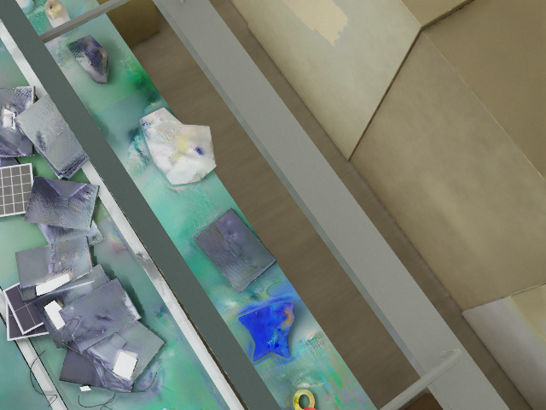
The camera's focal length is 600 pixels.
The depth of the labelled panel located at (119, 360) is 1.82 metres.
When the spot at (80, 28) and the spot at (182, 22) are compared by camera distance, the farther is the spot at (80, 28).
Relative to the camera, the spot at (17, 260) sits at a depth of 1.88 metres.
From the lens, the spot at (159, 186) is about 2.02 metres away.
